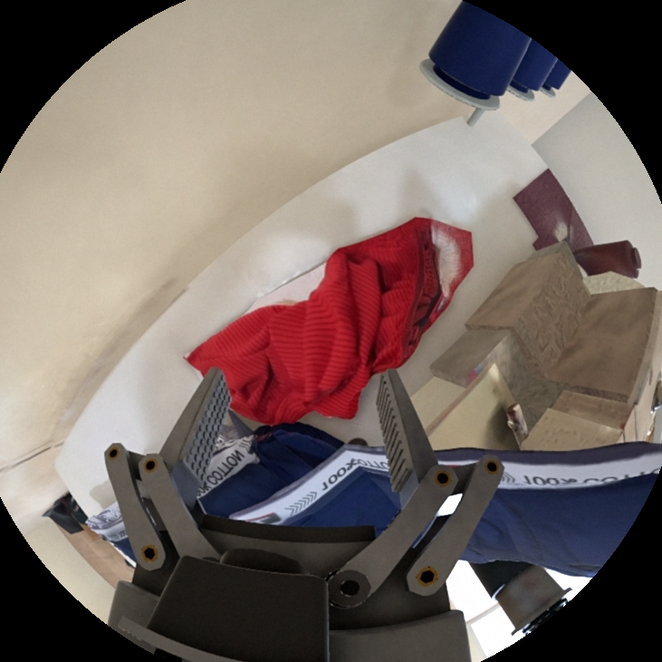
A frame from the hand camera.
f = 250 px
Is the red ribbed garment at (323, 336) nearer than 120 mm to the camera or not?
nope
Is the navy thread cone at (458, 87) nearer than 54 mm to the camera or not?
nope
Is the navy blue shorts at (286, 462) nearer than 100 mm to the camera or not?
nope
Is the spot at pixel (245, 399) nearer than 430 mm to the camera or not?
yep
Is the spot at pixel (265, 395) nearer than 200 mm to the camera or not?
nope
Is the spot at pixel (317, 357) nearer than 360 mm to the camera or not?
yep
